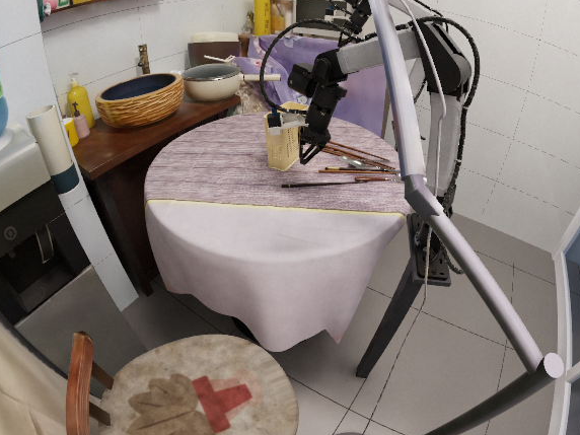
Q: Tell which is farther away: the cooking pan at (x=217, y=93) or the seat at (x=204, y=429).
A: the cooking pan
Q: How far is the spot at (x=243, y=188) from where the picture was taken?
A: about 81.5 cm
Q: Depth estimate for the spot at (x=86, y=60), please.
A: about 107.3 cm
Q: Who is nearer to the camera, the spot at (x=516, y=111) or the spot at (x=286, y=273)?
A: the spot at (x=286, y=273)
